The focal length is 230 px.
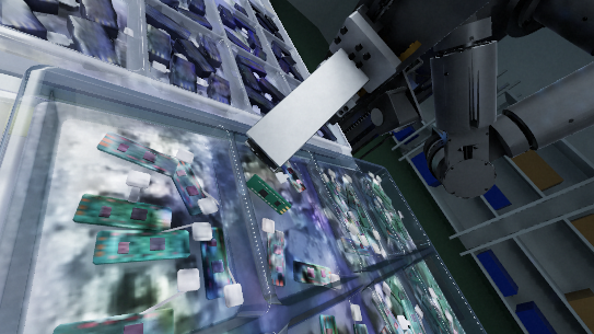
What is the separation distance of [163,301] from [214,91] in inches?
5.38

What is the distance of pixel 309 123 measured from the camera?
12.7cm

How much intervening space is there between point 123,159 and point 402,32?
0.467 ft

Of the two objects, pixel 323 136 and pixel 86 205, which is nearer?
pixel 86 205

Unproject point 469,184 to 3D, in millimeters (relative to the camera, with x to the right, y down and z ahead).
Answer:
(249, 25, 331)

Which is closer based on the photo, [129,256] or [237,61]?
[129,256]

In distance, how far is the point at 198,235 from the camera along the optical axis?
3.67 inches

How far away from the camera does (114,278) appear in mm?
75

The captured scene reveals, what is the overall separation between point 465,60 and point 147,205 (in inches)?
12.81

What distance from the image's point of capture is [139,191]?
0.093m

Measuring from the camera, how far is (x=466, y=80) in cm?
26.4

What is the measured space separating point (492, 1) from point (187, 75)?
0.558 meters

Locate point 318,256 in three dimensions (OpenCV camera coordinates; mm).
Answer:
(14, 54, 142)

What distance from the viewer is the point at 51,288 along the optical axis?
6.6 cm

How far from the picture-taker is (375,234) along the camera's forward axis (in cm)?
19.0

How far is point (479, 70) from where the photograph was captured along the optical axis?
25.8cm

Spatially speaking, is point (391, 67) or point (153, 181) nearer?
point (153, 181)

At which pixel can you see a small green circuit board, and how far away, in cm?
[267,197], 13.6 cm
